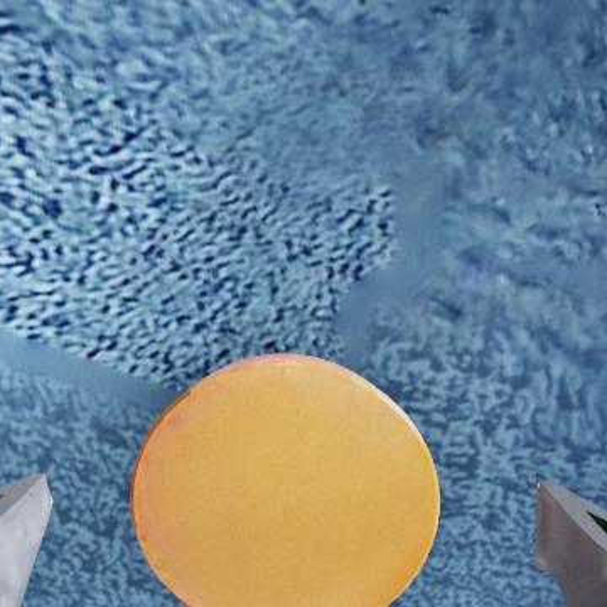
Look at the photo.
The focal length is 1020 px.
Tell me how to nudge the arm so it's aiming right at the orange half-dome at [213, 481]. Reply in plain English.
The horizontal and vertical correction to target the orange half-dome at [213, 481] is 1.0 cm to the left and 0.3 cm up.
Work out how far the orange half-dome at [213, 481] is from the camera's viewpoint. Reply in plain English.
The orange half-dome at [213, 481] lies at roughly 13.1 cm from the camera.
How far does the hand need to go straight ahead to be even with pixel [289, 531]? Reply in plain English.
The approach depth from the fingertips to pixel [289, 531] is about 0.8 cm.
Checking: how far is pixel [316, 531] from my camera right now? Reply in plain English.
Looking through the camera, pixel [316, 531] is about 13.3 cm away.
